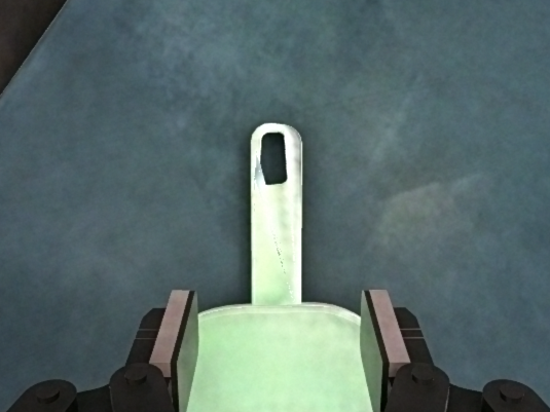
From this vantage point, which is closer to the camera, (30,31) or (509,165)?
(509,165)

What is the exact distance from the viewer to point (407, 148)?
305 mm

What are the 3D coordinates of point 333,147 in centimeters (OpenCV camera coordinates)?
(2.6, -2.7, 30.5)

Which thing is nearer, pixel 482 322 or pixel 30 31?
pixel 482 322

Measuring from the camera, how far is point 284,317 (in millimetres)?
287

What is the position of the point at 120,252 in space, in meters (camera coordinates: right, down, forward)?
(-0.068, 0.020, 0.304)

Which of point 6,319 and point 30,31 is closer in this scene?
point 6,319

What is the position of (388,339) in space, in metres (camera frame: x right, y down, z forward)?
(0.028, 0.033, 0.175)

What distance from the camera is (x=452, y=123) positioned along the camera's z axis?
12.02 inches

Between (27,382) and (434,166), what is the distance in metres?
0.200

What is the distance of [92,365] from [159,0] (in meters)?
0.165

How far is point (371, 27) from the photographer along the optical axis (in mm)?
307

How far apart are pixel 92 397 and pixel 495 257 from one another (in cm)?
19.9

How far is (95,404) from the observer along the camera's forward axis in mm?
159

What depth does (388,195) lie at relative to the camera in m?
0.304

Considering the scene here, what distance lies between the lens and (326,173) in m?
0.305

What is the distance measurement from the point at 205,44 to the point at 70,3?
0.065 m

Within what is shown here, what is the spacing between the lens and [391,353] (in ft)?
0.556

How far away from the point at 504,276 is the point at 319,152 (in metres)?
0.097

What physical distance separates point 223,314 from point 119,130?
0.308 ft

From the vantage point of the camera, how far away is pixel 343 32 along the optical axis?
307 millimetres
